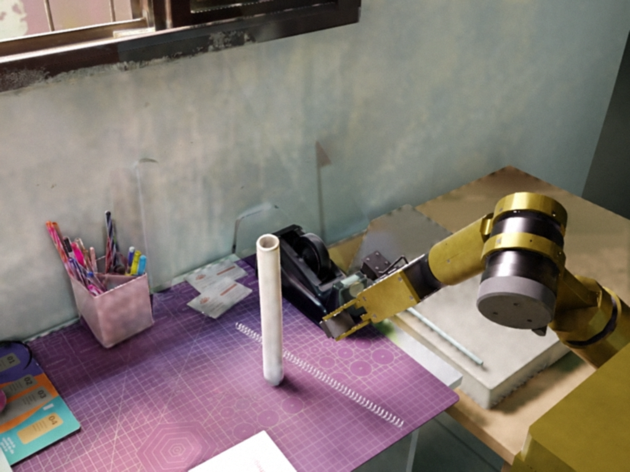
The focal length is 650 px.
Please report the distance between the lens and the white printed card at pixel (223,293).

106.1 cm

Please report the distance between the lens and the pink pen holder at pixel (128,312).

94.5 cm

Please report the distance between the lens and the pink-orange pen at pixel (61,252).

91.9 cm

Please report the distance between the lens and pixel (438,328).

103.1 cm

